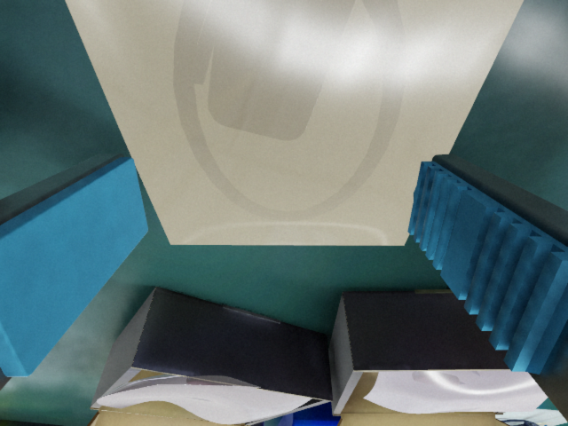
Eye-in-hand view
[request] State the gripper-frame displacement from the fingertips to the packet seen at x=243, y=400.
A: left by 1.8 cm, up by 11.4 cm, forward by 1.9 cm
B: left by 1.8 cm, down by 11.4 cm, forward by 1.9 cm
[reply] B
